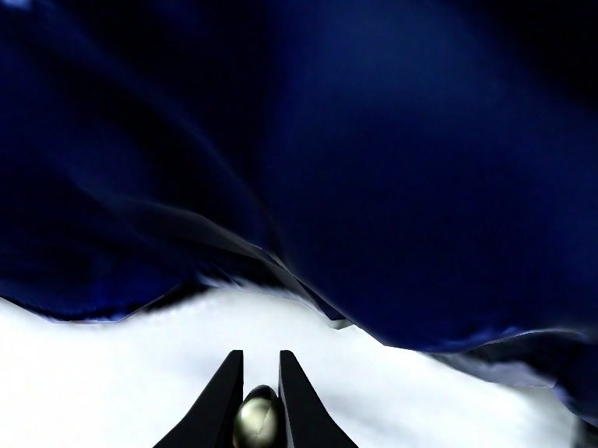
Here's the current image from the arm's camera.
> Depth ordering question: the surface at (507, 134) in front of the surface at (522, 375) relative to the camera?
A) Yes B) No
A)
> Depth ordering question: the surface at (323, 320) in front of the surface at (406, 333) relative to the camera?
A) No B) Yes
A)
> Depth ordering question: the surface at (87, 33) in front of the surface at (372, 329) relative to the camera?
A) No B) Yes
B)
> So how far away from us is the surface at (50, 192) in this picture?
A) 8 centimeters B) 17 centimeters C) 12 centimeters
B)
> what's the real distance the surface at (406, 333) to the surface at (507, 134)
A) 7 centimeters B) 4 centimeters
A)
